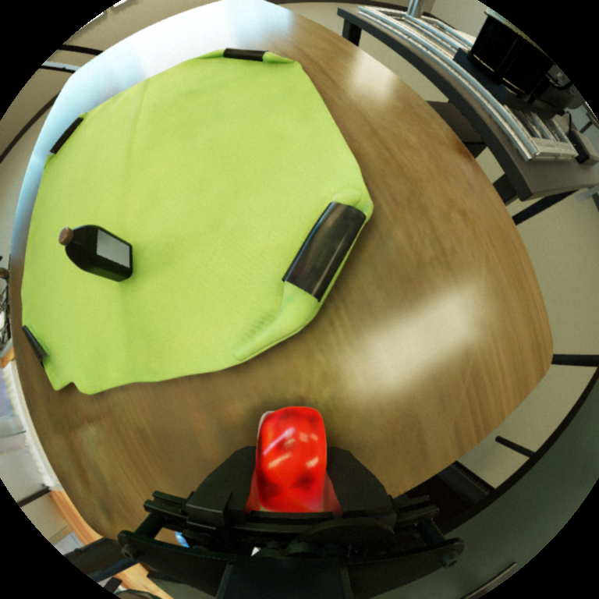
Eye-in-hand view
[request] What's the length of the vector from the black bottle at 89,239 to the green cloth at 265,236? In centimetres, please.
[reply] 8.6
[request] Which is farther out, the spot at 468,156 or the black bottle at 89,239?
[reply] spot at 468,156
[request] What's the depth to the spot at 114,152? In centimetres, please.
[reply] 12.4
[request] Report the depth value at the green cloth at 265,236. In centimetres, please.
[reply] 11.4
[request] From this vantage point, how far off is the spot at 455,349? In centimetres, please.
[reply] 10.9
